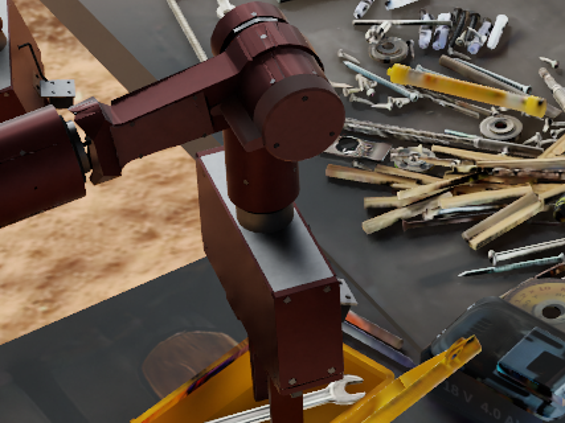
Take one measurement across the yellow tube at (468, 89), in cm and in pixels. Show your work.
Real span ≈ 13.1 cm
Edge pixels: (387, 71), (546, 108)
Span in pixels = √((546 - 387)² + (108 - 71)²) = 163 px
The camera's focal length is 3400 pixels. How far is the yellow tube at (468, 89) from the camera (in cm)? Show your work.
Distance from the camera = focal length × real span / span in pixels = 3400 × 13.1 / 163 = 273.3 cm
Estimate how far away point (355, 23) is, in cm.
269.3
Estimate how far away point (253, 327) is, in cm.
220.3
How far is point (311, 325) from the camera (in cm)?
215.0
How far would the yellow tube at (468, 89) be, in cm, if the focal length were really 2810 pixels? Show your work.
Distance from the camera = focal length × real span / span in pixels = 2810 × 13.1 / 163 = 225.8 cm
